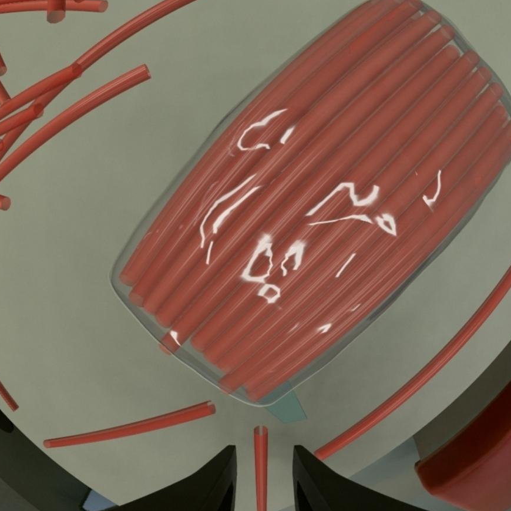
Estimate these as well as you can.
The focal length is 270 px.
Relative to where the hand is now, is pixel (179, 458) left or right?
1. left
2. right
1
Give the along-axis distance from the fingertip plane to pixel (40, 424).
0.5 in
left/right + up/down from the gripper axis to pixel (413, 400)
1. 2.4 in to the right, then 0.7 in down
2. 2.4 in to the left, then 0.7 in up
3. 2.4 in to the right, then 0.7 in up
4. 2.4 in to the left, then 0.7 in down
3
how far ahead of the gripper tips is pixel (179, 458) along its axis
0.5 in
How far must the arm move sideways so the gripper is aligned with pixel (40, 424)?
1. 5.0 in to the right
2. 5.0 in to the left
2
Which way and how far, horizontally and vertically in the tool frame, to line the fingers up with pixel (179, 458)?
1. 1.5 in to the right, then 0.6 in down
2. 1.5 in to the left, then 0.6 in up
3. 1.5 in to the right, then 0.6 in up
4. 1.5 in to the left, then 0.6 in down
4
